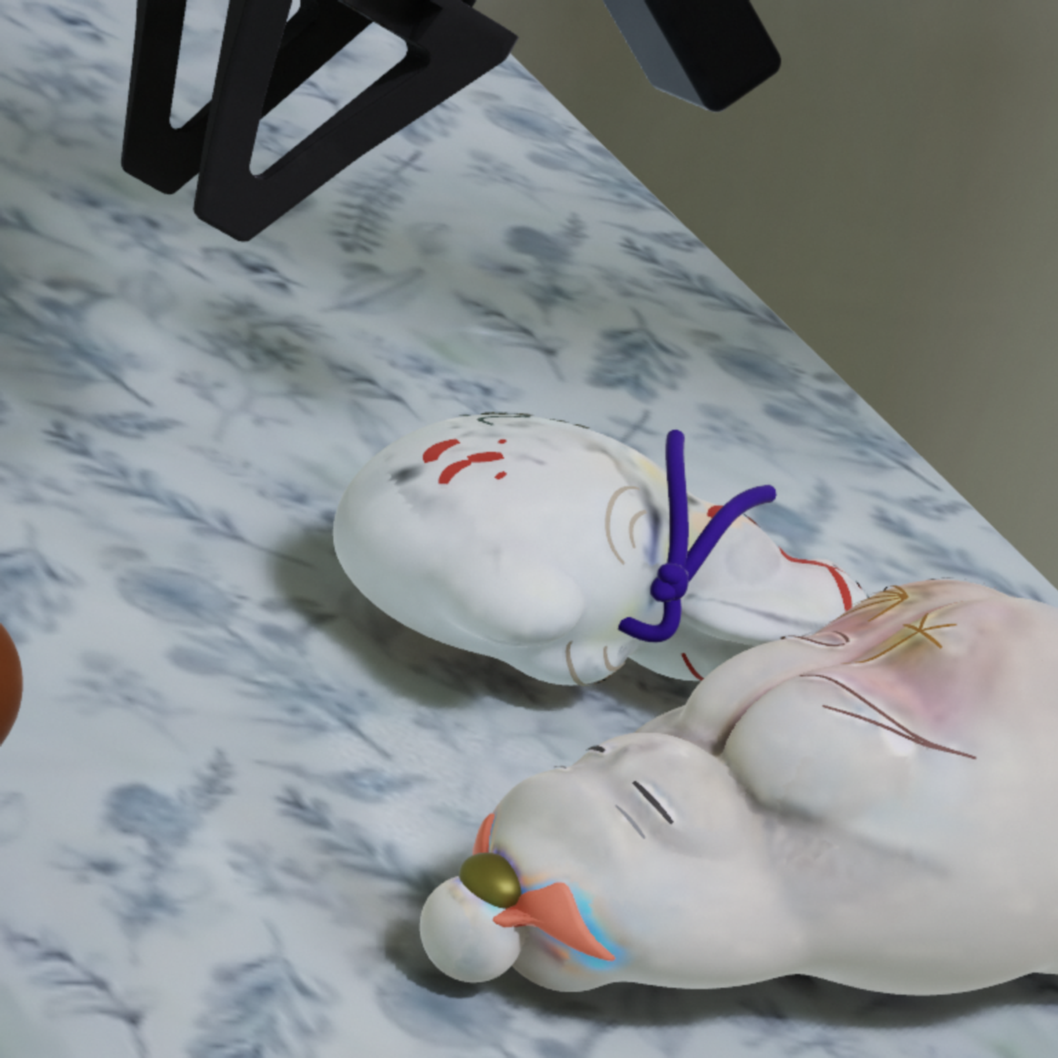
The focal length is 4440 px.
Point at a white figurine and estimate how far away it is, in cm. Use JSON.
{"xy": [506, 504], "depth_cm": 106.6}
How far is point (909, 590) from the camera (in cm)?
102.7
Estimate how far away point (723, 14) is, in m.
1.069
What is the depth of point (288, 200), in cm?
102.3
